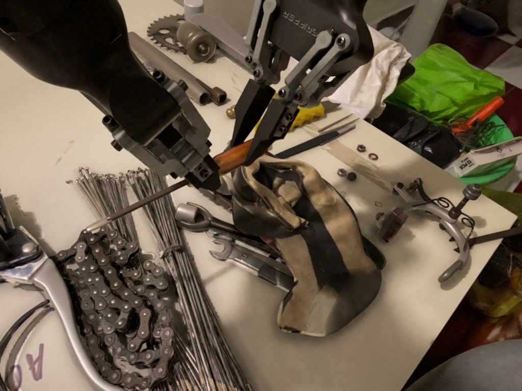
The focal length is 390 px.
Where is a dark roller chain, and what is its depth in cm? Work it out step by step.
Position in the image: (121, 280)
Edge pixels: (78, 326), (168, 289)
Size in the image = sqrt((168 - 78)^2 + (326 - 289)^2) = 97 px
True size ≈ 7.7 cm
Distance = focal length * true size / size in the image = 390 * 7.7 / 97 = 31.0 cm
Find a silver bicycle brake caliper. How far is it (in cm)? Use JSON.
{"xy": [392, 217], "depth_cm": 39.8}
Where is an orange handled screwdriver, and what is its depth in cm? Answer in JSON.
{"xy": [101, 224], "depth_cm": 26.1}
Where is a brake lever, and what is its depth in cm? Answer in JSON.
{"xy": [21, 265], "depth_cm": 33.2}
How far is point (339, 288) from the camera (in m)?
0.344
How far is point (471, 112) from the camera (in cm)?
101.9
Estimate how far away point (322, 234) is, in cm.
39.1
